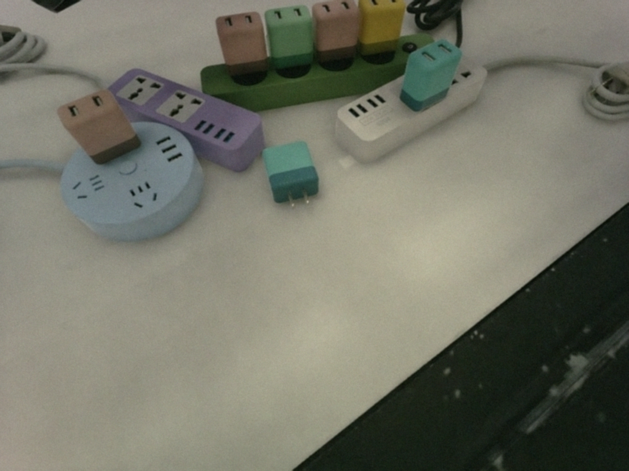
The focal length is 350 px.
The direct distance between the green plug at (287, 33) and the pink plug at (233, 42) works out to 4.9 cm.
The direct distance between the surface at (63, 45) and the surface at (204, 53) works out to 17.8 cm.
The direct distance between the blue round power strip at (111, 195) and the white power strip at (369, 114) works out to 23.0 cm.
